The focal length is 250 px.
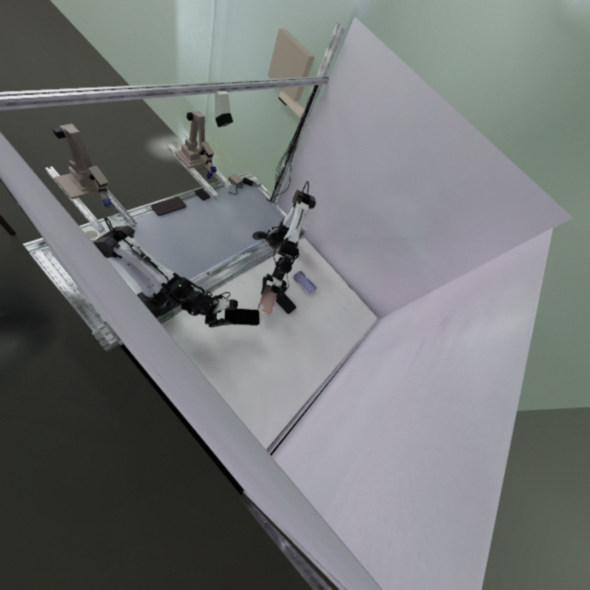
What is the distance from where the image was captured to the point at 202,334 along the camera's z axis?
114.7 cm

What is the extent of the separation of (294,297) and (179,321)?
60.9 centimetres

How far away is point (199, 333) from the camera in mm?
1145

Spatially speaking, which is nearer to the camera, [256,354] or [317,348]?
[256,354]

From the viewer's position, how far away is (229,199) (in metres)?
1.563

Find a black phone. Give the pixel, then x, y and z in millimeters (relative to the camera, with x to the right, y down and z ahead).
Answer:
(235,314), at (-250, 83, 1049)

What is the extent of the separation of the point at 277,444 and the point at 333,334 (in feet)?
2.012

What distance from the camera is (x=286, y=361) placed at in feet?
4.062

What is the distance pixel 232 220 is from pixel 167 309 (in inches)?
26.38

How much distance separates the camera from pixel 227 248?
4.584ft

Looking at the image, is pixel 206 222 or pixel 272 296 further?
pixel 206 222

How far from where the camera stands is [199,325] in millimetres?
1159

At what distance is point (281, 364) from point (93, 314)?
0.822m

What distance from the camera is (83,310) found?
3.299ft

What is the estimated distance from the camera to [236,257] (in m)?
1.395

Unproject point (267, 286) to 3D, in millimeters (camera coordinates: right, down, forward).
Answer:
(-137, -44, 1259)

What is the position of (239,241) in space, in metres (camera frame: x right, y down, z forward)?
(-0.324, -0.313, 1.450)

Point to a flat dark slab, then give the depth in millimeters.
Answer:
[178,202], 1399 millimeters

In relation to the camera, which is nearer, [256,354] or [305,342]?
[256,354]
